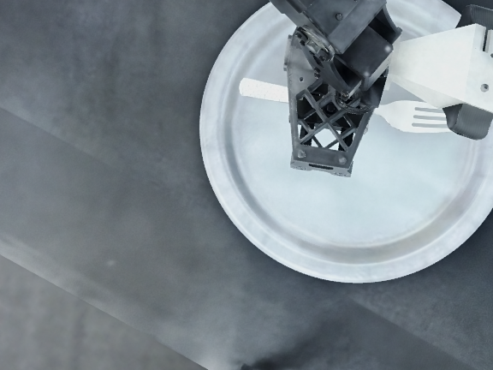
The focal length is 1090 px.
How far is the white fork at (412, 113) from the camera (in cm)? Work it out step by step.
Real size ~ 2.7 cm
Edges: (412, 101), (412, 132)
Size in pixels = 132 - 101 = 31 px
Distance = focal length * real size / size in pixels = 1090 * 2.7 / 31 = 94.9 cm
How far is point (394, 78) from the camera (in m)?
0.745
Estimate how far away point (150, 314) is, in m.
0.910
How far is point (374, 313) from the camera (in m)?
0.907
